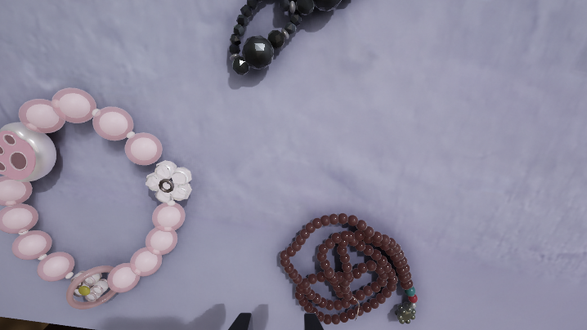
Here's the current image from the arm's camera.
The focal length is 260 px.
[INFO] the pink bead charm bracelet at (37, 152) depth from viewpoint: 9.9 cm
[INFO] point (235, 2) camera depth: 9.2 cm
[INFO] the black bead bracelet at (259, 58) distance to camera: 8.9 cm
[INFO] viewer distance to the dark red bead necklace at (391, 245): 11.8 cm
